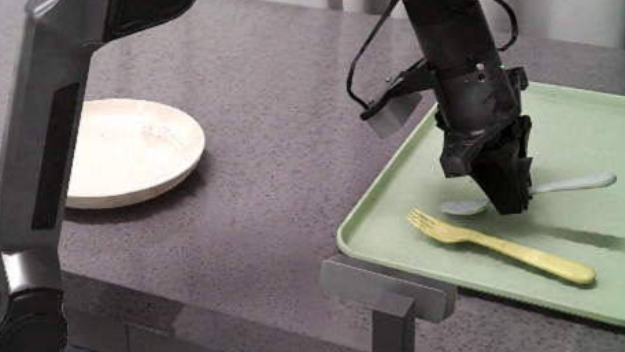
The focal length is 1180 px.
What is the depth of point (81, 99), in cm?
83.8
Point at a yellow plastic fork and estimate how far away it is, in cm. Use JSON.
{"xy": [576, 274], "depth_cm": 92.8}
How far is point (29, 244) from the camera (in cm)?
86.3
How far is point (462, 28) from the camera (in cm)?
93.4
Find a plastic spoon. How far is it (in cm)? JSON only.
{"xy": [602, 182], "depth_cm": 93.8}
